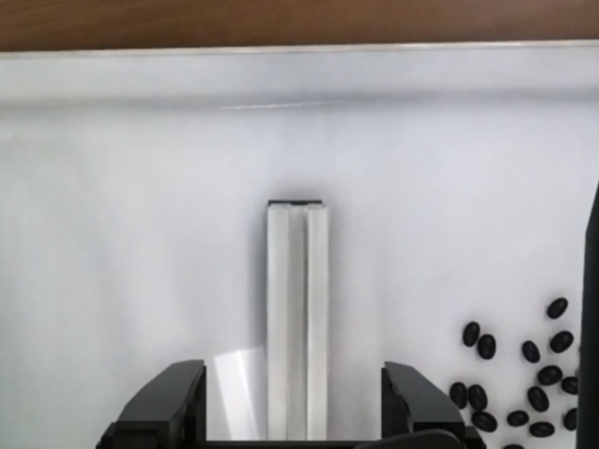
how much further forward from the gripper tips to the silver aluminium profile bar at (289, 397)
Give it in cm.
0.8 cm
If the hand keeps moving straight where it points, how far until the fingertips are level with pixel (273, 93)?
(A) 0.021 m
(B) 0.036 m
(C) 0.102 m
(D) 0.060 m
A
